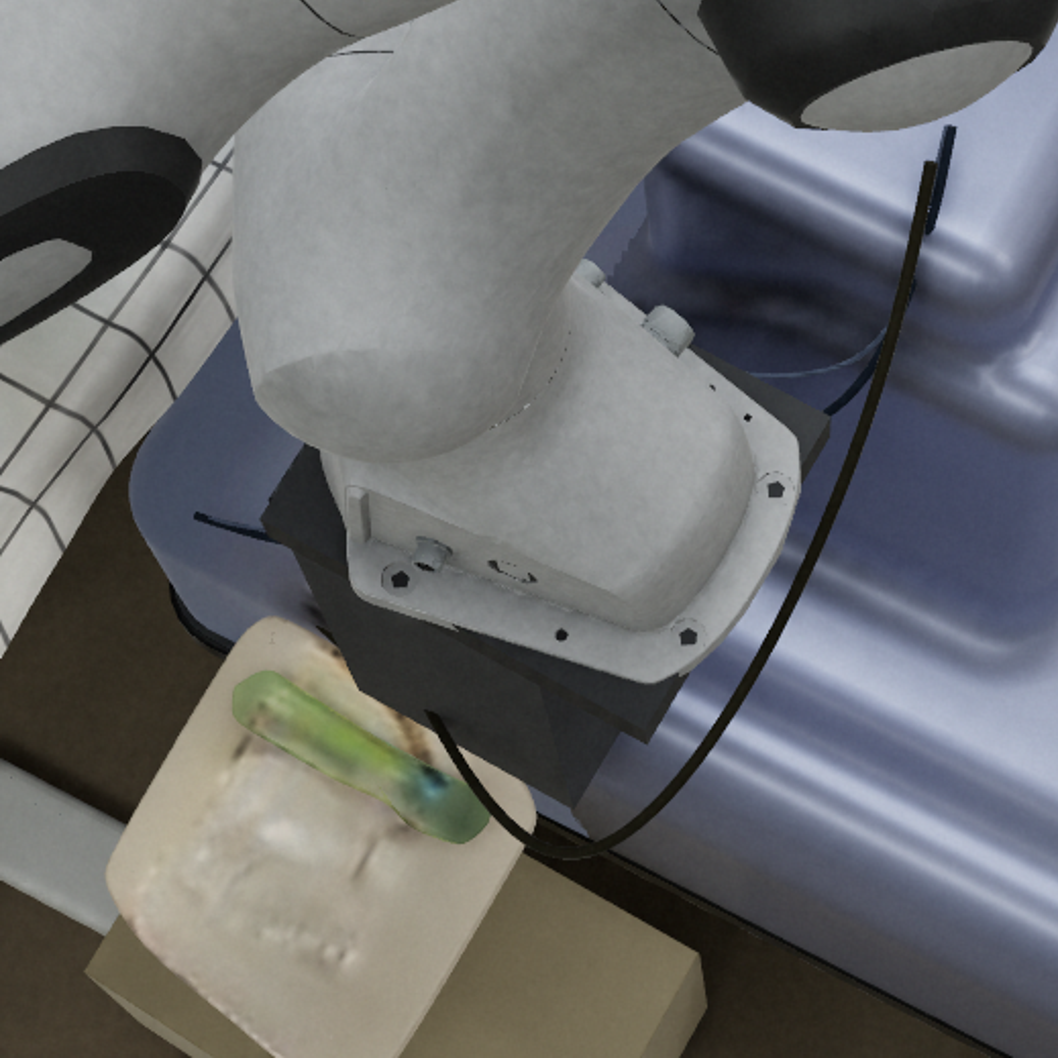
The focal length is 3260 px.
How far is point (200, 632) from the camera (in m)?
2.07
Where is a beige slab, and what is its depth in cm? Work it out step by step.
Pixel: (229, 873)
Opposite edges: (163, 764), (464, 949)
Size in the image = sqrt((464 - 163)^2 + (949 - 764)^2) = 353 px
True size ≈ 20.7 cm
Distance = focal length * true size / size in the image = 3260 * 20.7 / 353 = 191.2 cm
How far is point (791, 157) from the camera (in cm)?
153.6
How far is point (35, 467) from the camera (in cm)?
152.1
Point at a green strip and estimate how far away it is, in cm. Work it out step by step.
Pixel: (296, 734)
Opposite edges: (234, 686), (483, 830)
Size in the image = sqrt((483 - 234)^2 + (830 - 686)^2) = 288 px
True size ≈ 16.9 cm
Distance = focal length * true size / size in the image = 3260 * 16.9 / 288 = 191.3 cm
